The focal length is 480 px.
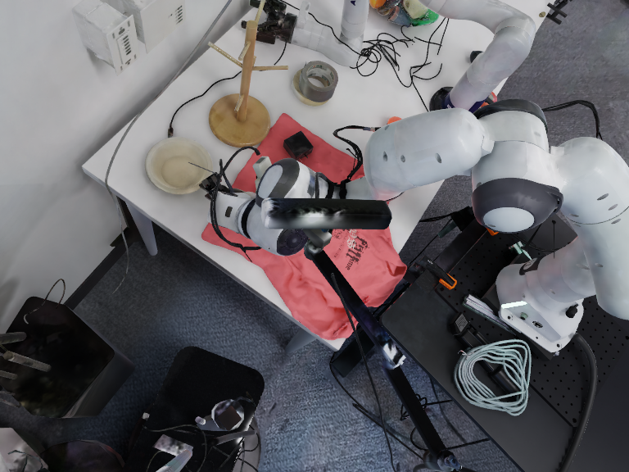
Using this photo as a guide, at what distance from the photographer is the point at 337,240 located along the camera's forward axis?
3.993ft

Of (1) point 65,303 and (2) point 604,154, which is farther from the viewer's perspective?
(1) point 65,303

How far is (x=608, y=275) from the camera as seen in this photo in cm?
79.8

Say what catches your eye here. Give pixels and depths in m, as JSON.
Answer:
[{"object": "wooden mug tree", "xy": [233, 117], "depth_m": 1.272}, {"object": "beige tape roll", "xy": [300, 97], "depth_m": 1.339}, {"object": "grey tape roll", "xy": [312, 67], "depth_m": 1.320}, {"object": "cream bowl", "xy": [161, 163], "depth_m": 1.194}, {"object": "black power adapter", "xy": [300, 147], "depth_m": 1.248}]

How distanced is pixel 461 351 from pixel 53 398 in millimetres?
1050

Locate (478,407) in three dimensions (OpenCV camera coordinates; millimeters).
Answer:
(380, 398, 1103)

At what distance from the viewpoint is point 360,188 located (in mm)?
895

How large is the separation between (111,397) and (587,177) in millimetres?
1588

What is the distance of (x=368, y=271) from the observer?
3.964 feet

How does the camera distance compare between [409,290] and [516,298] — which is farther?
[409,290]

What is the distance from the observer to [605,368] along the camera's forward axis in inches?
46.70

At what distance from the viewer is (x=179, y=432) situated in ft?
4.255

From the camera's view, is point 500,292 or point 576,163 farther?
point 500,292

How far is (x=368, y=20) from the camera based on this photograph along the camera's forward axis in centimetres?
151.3

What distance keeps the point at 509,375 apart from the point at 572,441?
0.227 meters

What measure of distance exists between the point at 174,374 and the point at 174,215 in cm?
48.2

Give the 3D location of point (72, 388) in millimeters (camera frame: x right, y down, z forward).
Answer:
(-642, 405, 1261)

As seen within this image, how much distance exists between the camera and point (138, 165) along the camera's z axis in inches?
46.58
